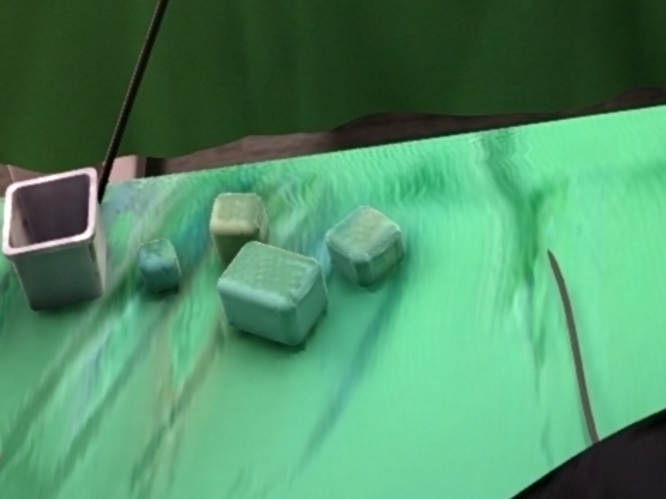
Which is farther away in this picture, the green block at <264, 285> or the point at <374, 19>?
Probably the point at <374, 19>.

What is the depth value of the point at <16, 382>? No need to be exact.
Roughly 1.7m.

What's the depth of the point at <390, 93> in this frame? No need to be exact.
The camera is 2.2m from the point at <390, 93>.

Give me the range from the camera to the point at <153, 377>. No need to be exact.
That's 1.7m.

For this image, determine the depth of the small tub at <59, 234>. No need to be exact.
The depth is 1.7m.

How far is the point at <216, 489> from me, looking through this camera? No need to be exact.
About 1.6m.

Is the separation between the point at <119, 192> and the camera under 0.7m? True or false?
false

